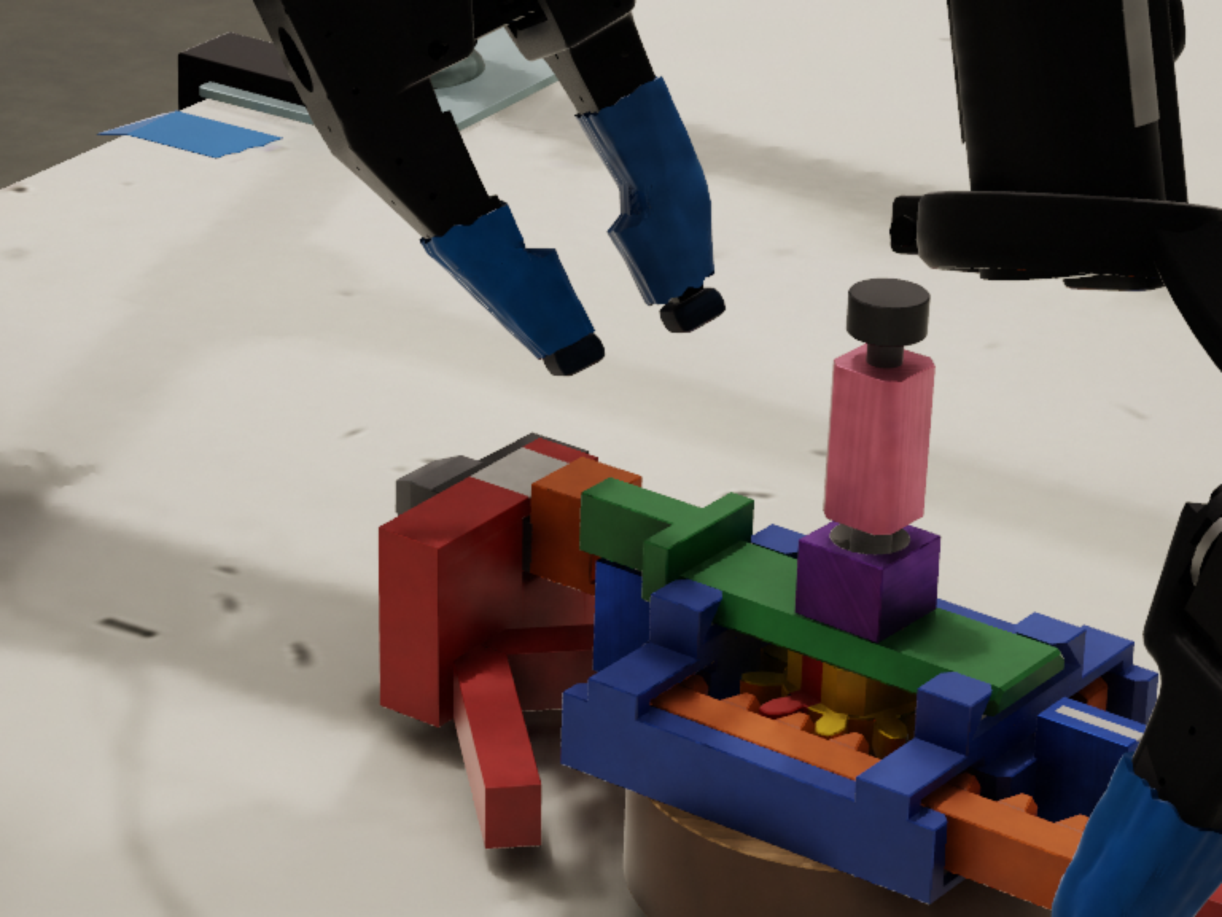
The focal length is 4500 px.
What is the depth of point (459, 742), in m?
0.943
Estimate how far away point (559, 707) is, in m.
0.944
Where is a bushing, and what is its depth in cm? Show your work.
Pixel: (879, 602)
Opposite edges: (797, 578), (936, 586)
Span in pixels = sqrt((936 - 797)^2 + (586 - 578)^2) = 139 px
Real span: about 2.7 cm
Distance from the camera = focal length * real span / span in pixels = 4500 * 2.7 / 139 = 87.4 cm
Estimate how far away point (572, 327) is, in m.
0.919
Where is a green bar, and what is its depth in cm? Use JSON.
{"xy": [664, 527], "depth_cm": 89.3}
